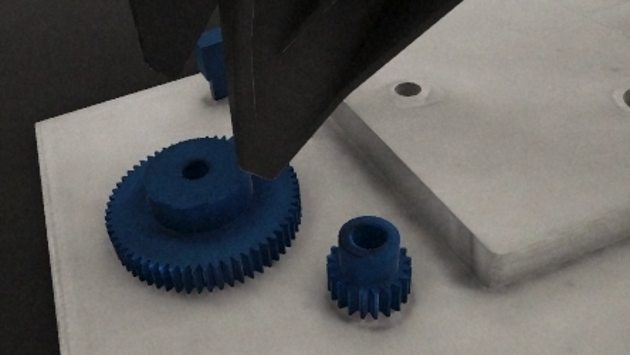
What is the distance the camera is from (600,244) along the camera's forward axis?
6.65 inches

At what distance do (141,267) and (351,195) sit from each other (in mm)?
71

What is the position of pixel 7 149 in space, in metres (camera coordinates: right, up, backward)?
(-0.133, 0.012, -0.230)

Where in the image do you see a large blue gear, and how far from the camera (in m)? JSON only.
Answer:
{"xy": [202, 232], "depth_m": 0.166}

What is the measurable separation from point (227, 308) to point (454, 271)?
0.207ft

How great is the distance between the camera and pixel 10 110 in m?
0.254

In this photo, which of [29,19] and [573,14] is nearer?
[573,14]

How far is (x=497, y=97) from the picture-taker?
203 mm

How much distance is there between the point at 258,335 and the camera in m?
0.151

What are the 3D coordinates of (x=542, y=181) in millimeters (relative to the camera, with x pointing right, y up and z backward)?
(62, -1, -171)

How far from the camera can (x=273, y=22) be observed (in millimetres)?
116

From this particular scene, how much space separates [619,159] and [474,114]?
1.65 inches

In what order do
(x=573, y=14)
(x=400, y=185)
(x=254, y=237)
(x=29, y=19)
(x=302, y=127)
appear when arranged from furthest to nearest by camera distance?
(x=29, y=19), (x=573, y=14), (x=400, y=185), (x=254, y=237), (x=302, y=127)

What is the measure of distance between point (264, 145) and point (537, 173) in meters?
0.083

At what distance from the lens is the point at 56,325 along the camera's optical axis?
0.530 feet

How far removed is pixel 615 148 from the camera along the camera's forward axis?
7.09 inches

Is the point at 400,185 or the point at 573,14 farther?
the point at 573,14

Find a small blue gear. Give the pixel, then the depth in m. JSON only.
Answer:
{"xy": [379, 269], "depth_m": 0.146}

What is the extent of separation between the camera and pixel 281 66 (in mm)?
123
